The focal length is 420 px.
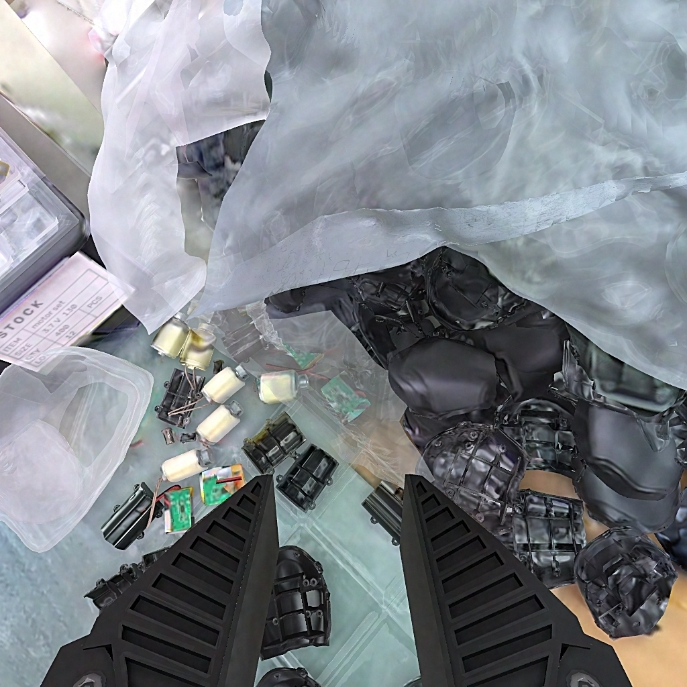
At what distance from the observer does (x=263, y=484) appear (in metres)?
0.104

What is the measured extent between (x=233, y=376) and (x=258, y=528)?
0.208 metres

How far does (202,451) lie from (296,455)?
0.065m

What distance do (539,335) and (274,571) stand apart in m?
0.186

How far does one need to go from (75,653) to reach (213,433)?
21.9 centimetres

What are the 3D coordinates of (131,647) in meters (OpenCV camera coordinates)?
(-0.036, 0.051, 0.070)

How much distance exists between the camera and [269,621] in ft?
0.835

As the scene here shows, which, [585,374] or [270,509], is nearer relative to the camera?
[270,509]

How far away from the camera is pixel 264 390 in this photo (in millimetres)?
290

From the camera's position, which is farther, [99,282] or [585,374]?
[99,282]

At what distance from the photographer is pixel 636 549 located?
236 millimetres

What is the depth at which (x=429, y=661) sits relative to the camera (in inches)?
3.16

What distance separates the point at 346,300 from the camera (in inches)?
11.22

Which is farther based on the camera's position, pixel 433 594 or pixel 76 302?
pixel 76 302

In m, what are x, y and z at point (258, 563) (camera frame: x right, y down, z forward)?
(-0.019, 0.048, 0.091)

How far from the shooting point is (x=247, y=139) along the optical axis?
295 millimetres

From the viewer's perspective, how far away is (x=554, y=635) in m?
0.072
